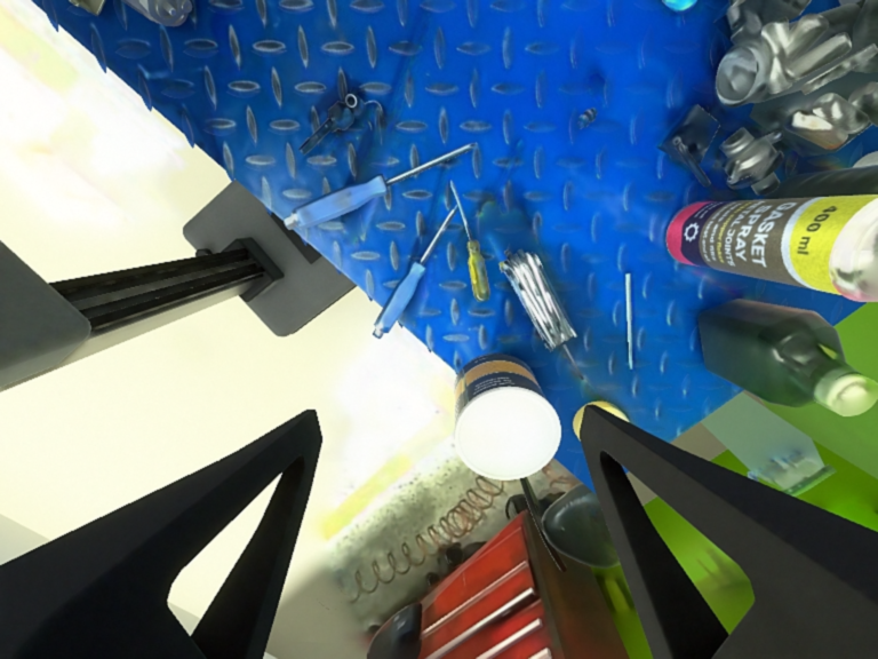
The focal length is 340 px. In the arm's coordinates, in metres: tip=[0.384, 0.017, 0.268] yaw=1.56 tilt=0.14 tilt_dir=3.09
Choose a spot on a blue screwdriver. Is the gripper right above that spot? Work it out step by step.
Blue screwdriver: pixel (351, 198)
Where the gripper would land: (443, 276)
Error right in the image ≈ -0.088 m
Error up in the image ≈ 0.082 m
Image right, in the arm's axes = (cos(yaw), sin(yaw)) = (cos(1.56), sin(1.56)) = (0.011, 1.000)
Image up, in the arm's axes = (-sin(yaw), cos(yaw)) = (-1.000, 0.011)
Move = error right × image right + error up × image up = -0.088 × (0.011, 1.000) + 0.082 × (-1.000, 0.011) = (-0.083, -0.087) m
Goal = tip + move = (0.384, 0.017) + (-0.083, -0.087) = (0.301, -0.070) m
Length of the move = √((-0.083)² + (-0.087)²) = 0.120 m
Lined up (within 0.02 m)? 0.120 ≥ 0.02, so no
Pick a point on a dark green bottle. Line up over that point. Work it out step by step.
Dark green bottle: pixel (774, 358)
Where the gripper would land: (443, 276)
Error right in the image ≈ 0.295 m
Error up in the image ≈ -0.061 m
Image right, in the arm's axes = (cos(yaw), sin(yaw)) = (cos(1.56), sin(1.56)) = (0.011, 1.000)
Image up, in the arm's axes = (-sin(yaw), cos(yaw)) = (-1.000, 0.011)
Move = error right × image right + error up × image up = 0.295 × (0.011, 1.000) + (-0.061) × (-1.000, 0.011) = (0.064, 0.294) m
Goal = tip + move = (0.384, 0.017) + (0.064, 0.294) = (0.448, 0.311) m
Length of the move = √(0.064² + 0.294²) = 0.301 m
Lined up already (within 0.02 m)? 0.301 ≥ 0.02, so no
